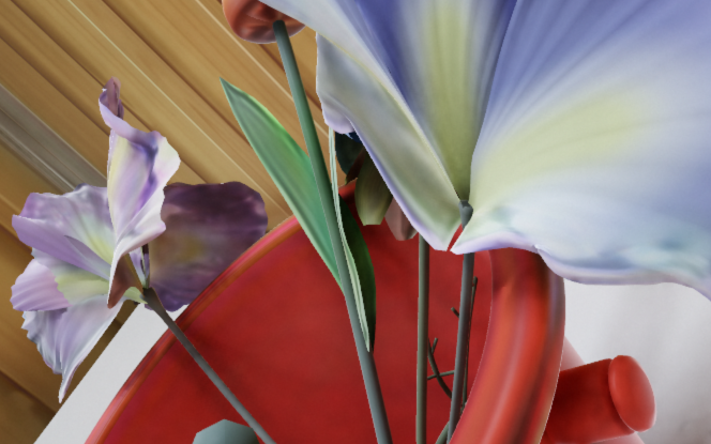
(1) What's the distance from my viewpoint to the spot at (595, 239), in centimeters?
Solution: around 15.4 cm
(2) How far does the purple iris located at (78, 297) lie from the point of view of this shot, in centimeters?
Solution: around 32.4 cm
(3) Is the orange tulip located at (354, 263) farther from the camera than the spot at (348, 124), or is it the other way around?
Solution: the orange tulip located at (354, 263)
